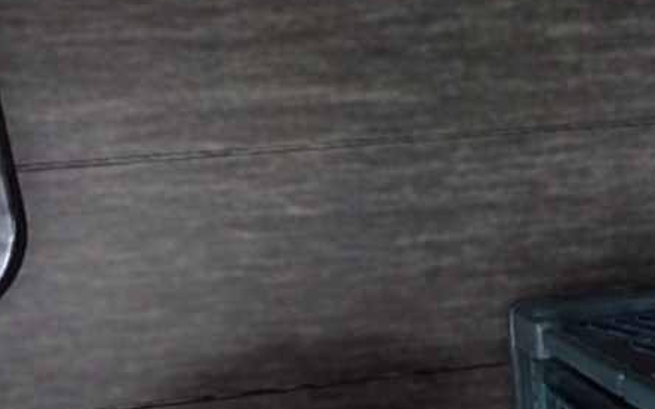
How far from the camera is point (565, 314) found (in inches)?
7.10

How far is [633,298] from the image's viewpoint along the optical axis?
0.183m

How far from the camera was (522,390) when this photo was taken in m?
0.192

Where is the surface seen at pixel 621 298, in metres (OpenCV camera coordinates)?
(0.100, 0.032, 0.189)

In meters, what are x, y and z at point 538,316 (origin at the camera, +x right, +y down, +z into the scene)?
(0.068, 0.036, 0.179)

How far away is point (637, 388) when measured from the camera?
0.415 feet

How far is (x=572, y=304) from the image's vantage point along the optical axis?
188mm

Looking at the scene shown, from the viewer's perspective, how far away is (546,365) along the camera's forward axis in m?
0.184

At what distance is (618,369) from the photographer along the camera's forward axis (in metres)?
0.135

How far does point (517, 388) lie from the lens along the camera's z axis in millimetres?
195

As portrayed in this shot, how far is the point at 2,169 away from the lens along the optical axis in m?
0.175
